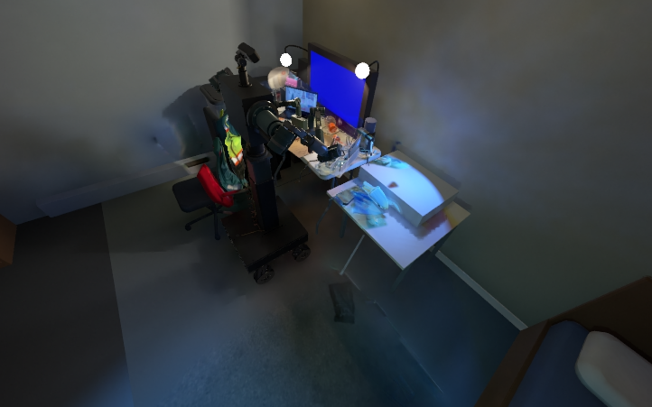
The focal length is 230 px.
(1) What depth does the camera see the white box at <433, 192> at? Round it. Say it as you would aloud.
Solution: one hundred sixty-four centimetres
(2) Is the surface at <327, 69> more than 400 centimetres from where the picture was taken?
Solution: no
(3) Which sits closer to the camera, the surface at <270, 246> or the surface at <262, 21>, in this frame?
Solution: the surface at <270, 246>
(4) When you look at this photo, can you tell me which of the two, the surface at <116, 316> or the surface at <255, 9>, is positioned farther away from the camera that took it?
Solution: the surface at <255, 9>
